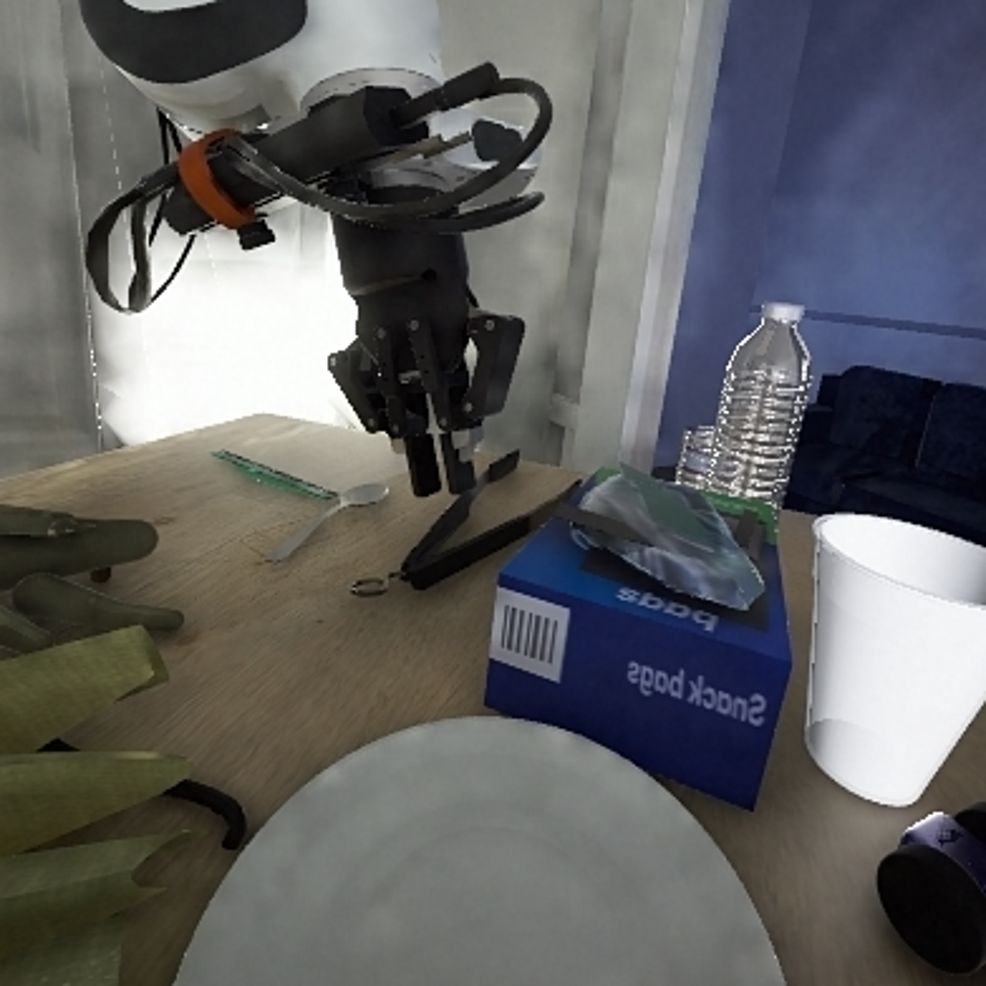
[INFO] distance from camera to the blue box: 24.1 centimetres
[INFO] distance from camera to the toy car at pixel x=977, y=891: 17.7 centimetres
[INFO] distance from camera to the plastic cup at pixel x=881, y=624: 21.8 centimetres
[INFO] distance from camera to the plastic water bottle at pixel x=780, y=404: 40.7 centimetres
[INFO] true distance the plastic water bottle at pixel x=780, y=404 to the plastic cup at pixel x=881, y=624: 21.6 centimetres
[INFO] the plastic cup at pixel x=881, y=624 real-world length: 12.4 centimetres
